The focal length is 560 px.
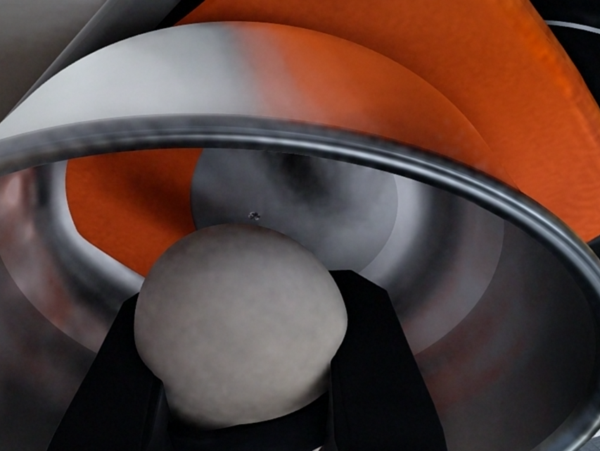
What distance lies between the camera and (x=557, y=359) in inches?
3.86

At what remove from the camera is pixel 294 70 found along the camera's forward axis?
6.9 centimetres

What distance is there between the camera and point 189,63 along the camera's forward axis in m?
0.070

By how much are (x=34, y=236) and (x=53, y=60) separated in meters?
0.038

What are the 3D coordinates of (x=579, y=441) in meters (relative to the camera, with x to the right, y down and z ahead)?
(0.047, 0.037, 0.096)

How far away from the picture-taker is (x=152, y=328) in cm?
8.7

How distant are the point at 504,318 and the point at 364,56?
6.5cm

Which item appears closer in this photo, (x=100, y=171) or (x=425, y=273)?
(x=100, y=171)

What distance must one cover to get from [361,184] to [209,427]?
0.058m

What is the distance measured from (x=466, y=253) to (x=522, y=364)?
0.027 metres

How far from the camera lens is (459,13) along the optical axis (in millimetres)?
94

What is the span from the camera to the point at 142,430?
83mm

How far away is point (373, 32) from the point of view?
0.315 feet

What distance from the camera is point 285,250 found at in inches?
3.48

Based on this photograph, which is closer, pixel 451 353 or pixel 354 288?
pixel 354 288

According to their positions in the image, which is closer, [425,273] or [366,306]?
[366,306]

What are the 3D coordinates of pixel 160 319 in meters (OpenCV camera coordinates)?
(-0.021, 0.014, 0.085)

